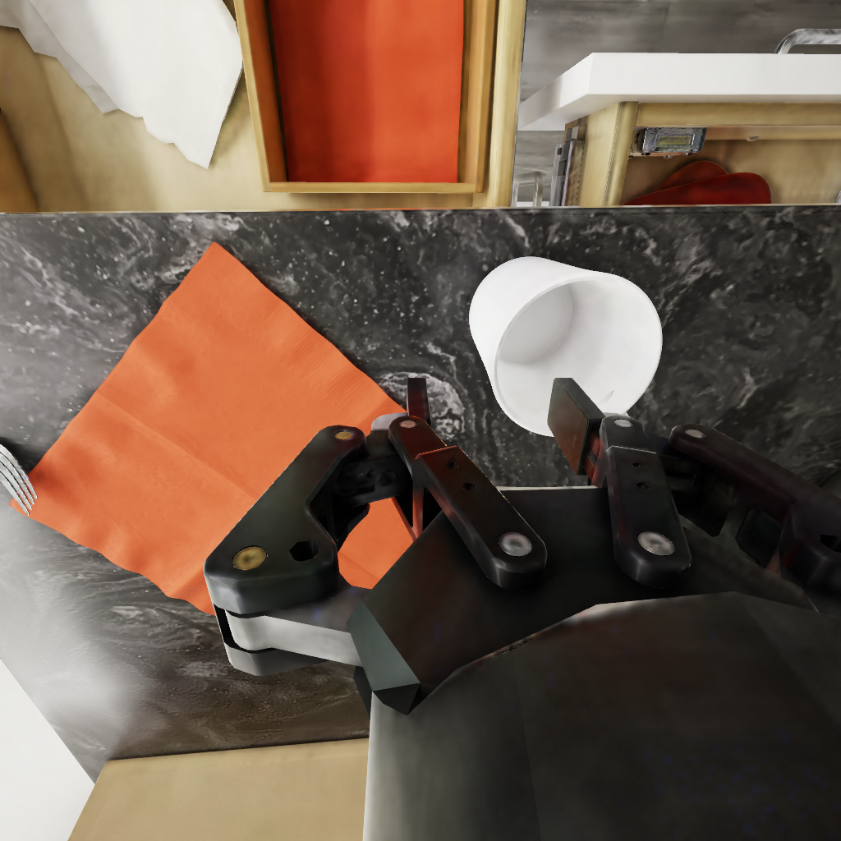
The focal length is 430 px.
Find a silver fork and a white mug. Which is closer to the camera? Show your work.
Silver fork: at (13, 475), depth ≈ 27.2 cm
White mug: at (530, 310), depth ≈ 24.7 cm
Compare the depths: 24.7 < 27.2
Closer: white mug
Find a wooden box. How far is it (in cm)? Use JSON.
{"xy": [256, 39], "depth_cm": 27.0}
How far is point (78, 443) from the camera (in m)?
0.272
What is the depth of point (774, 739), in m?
0.033
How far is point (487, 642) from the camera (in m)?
0.066
